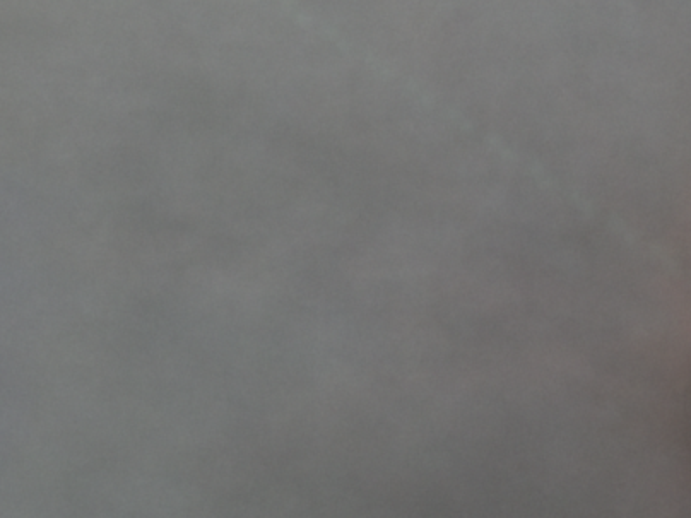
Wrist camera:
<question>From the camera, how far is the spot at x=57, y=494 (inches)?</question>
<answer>Somewhere near 14.1 in.</answer>
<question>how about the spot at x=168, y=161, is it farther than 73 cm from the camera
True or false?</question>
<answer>False</answer>
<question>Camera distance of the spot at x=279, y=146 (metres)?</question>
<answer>I'd estimate 0.314 m.</answer>
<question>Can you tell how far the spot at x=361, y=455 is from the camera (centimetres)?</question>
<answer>The camera is 34.7 cm from the spot at x=361, y=455.</answer>
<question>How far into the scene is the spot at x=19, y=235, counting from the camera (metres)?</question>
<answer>Approximately 0.327 m.</answer>
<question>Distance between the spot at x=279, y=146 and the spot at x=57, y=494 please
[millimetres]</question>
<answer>That's roughly 82 mm.</answer>
